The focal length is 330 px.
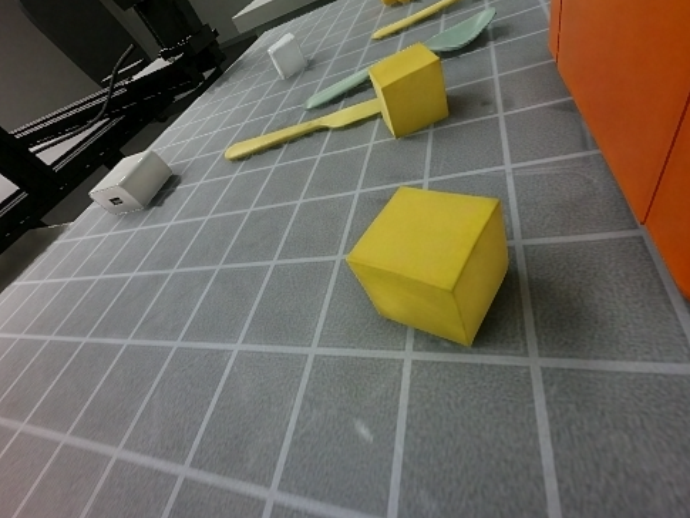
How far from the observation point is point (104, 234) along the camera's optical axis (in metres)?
0.286

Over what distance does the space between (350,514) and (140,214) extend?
28.6 cm

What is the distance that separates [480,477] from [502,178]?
121mm

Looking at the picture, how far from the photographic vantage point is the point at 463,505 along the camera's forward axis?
0.270 feet

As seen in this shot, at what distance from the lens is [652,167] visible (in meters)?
0.095

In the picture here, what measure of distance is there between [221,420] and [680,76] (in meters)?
0.173

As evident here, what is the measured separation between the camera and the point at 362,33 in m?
0.380

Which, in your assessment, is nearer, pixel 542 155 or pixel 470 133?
pixel 542 155

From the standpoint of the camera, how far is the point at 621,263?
105mm

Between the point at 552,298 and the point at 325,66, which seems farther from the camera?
the point at 325,66

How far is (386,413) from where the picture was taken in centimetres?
10.4

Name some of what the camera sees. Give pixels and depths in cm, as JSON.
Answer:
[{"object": "yellow cube", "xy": [409, 106], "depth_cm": 19.1}, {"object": "white charger plug", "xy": [120, 195], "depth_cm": 27.7}, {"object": "green spoon", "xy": [451, 40], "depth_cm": 26.0}, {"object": "yellow knife", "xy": [271, 138], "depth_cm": 26.6}, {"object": "white block", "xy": [285, 59], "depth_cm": 36.2}]

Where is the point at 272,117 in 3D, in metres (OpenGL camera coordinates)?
(-0.069, 0.136, -0.316)

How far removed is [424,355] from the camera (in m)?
0.111

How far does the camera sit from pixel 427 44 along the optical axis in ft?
0.851

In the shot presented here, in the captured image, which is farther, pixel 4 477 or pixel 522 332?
pixel 4 477

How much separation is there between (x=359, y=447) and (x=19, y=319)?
0.284 meters

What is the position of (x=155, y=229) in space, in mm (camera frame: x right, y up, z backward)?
(-145, 22, -254)
